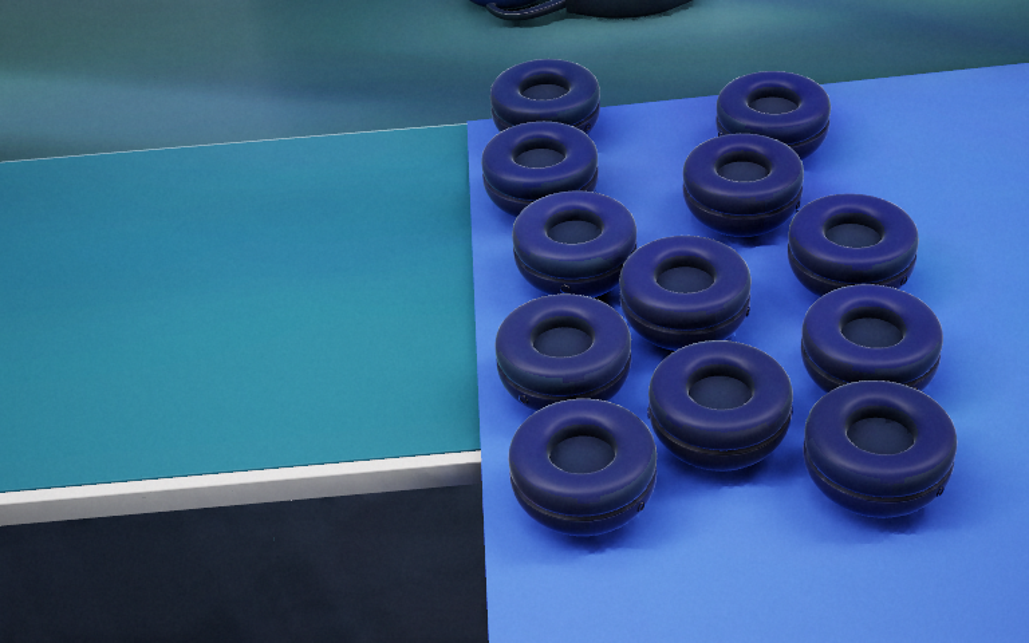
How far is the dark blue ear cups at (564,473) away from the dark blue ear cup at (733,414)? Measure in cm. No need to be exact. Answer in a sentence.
The direct distance between the dark blue ear cups at (564,473) and the dark blue ear cup at (733,414) works out to 10 cm.
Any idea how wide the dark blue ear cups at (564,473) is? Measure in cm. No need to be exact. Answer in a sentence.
Width-wise, the dark blue ear cups at (564,473) comes in at 8 cm.
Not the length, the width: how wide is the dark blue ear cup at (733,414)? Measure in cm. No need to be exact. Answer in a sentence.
The width across the dark blue ear cup at (733,414) works out to 8 cm.
